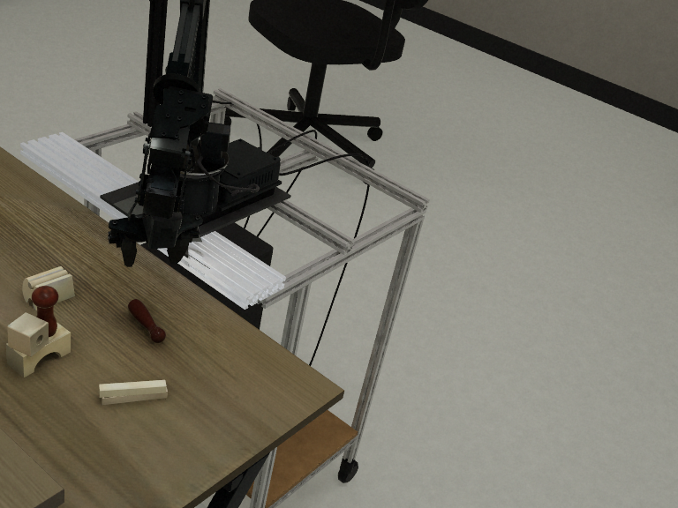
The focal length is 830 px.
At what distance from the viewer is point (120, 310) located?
3.278 ft

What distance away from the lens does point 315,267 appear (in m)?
1.201

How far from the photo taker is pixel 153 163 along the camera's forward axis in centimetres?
82.0

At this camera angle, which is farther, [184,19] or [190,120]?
[184,19]

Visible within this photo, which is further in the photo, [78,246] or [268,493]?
[268,493]

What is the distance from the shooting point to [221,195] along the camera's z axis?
120.7cm

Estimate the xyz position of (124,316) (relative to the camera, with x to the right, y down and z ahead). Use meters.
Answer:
(-0.259, 0.075, 0.992)

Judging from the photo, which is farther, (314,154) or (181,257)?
(314,154)

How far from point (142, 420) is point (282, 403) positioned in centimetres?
15.5

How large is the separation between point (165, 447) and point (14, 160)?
0.611 metres

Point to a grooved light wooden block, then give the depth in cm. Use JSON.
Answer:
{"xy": [65, 283], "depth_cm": 98.3}

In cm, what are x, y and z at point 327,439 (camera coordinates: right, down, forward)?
(-2.4, 36.8, 163.9)

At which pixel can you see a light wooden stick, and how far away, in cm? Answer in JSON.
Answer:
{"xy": [106, 390], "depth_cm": 85.9}

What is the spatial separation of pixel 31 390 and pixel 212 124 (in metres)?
0.459

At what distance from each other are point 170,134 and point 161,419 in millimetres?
298

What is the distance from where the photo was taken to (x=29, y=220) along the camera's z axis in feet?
3.674

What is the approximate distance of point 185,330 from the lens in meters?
0.992

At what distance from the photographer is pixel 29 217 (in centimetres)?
112.5

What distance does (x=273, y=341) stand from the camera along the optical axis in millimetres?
1005
